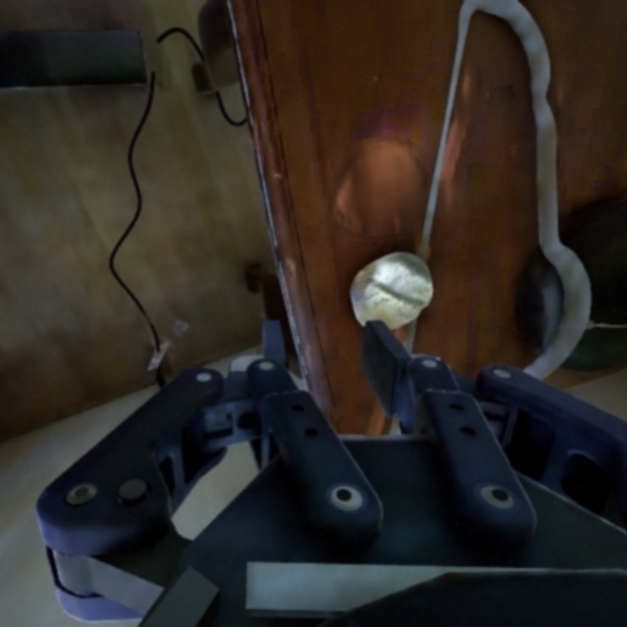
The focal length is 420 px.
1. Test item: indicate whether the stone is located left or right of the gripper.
right
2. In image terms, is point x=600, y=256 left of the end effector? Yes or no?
no
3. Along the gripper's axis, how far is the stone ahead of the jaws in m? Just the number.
0.126
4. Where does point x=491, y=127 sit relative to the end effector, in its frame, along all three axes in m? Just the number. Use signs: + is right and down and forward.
(+0.141, -0.090, +0.165)
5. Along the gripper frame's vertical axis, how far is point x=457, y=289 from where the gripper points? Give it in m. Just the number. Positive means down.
+0.029
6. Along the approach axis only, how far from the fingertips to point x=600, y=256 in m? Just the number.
0.157
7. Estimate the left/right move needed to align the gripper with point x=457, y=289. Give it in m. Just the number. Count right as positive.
+0.137
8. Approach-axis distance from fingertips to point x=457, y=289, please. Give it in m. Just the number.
0.166
